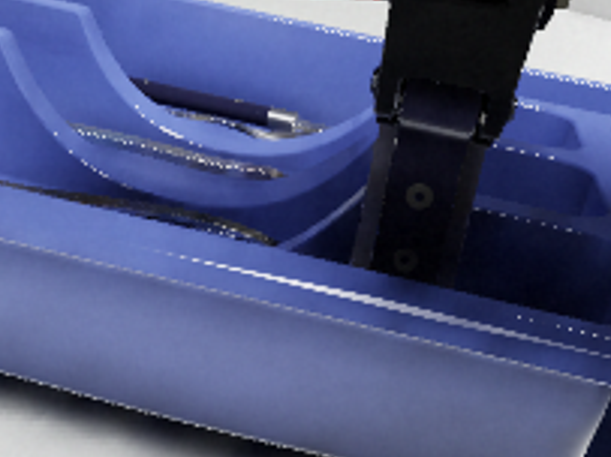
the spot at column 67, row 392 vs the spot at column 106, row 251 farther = The spot at column 67, row 392
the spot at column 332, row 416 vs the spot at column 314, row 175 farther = The spot at column 314, row 175
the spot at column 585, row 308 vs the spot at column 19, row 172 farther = The spot at column 19, row 172
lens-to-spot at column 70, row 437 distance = 0.221m
